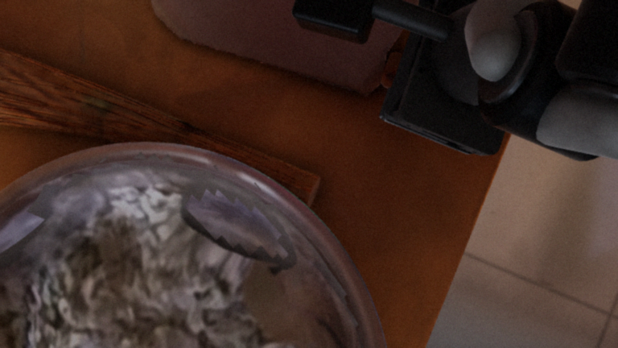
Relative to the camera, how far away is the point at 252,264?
480 millimetres

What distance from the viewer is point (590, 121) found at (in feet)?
0.784

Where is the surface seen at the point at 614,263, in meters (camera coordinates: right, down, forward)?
(0.551, 0.162, 1.209)

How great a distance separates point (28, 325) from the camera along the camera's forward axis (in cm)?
47.4

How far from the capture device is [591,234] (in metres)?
1.218

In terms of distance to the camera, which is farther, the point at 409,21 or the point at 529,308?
the point at 529,308

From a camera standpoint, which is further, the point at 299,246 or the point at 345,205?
the point at 345,205

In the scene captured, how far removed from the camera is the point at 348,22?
35.4 centimetres

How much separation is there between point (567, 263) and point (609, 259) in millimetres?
74

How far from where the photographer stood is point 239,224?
478mm

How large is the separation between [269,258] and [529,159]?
0.883 metres

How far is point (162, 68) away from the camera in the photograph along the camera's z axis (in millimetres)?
518

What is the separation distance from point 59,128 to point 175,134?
94mm

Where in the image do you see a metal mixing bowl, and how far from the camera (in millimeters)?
(14, 227), 451 millimeters

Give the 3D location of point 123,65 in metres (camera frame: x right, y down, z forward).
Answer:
(-0.144, -0.084, 0.521)

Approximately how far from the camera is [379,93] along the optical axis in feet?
1.634

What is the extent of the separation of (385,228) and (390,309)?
0.058 m

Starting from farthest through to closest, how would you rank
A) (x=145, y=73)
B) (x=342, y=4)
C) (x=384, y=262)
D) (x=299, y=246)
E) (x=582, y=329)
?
(x=582, y=329)
(x=145, y=73)
(x=384, y=262)
(x=299, y=246)
(x=342, y=4)
